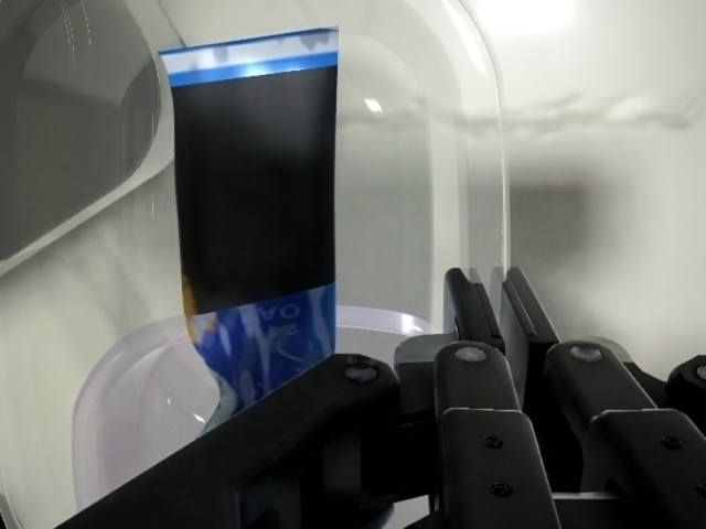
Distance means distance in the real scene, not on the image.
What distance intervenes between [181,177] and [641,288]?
0.581 feet

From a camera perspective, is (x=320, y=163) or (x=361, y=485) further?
(x=320, y=163)

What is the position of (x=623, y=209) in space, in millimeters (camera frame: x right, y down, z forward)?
(100, -20, 286)

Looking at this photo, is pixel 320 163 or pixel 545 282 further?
pixel 545 282

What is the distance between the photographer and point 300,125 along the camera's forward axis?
0.21 metres

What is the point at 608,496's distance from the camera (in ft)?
0.32

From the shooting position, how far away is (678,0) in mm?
268

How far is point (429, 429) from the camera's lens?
119mm

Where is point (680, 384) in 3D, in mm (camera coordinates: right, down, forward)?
(50, 18, 117)

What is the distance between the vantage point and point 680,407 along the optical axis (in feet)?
0.39

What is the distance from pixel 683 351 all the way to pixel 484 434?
0.747ft

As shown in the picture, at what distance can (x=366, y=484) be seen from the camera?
0.388 ft

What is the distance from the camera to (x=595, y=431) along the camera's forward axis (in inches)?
4.07

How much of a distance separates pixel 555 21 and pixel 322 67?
109 mm

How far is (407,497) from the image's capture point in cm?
12.2

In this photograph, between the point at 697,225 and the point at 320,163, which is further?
the point at 697,225

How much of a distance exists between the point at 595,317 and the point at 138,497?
0.24 m
